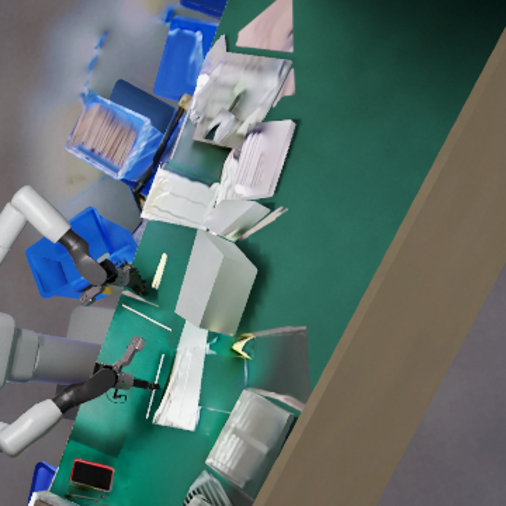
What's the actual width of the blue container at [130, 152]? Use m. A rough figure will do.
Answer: Looks like 0.4 metres.
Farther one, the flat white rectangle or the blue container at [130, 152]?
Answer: The blue container is further away.
